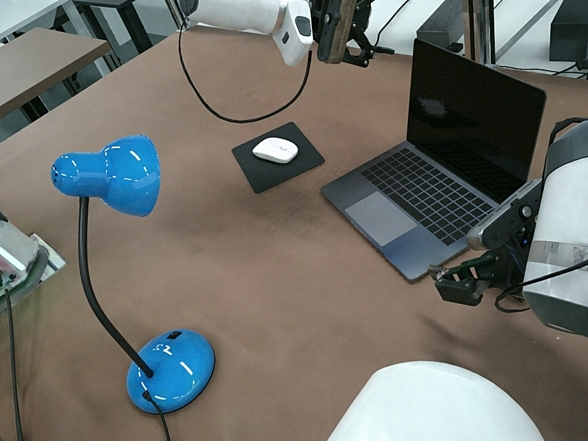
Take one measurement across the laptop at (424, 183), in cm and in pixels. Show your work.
Actual size: about 33.4 cm
Endpoints: (381, 252), (496, 70)
Apparent size = sqrt((496 - 381)^2 + (252 - 70)^2) = 215 px
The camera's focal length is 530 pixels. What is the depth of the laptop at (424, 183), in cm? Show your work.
Depth = focal length * actual size / apparent size = 530 * 33.4 / 215 = 82.3 cm
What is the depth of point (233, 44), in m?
1.723
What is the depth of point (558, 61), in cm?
116.1
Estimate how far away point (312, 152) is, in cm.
114.6
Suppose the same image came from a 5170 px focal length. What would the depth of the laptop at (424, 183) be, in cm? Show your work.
Depth = focal length * actual size / apparent size = 5170 * 33.4 / 215 = 803.2 cm
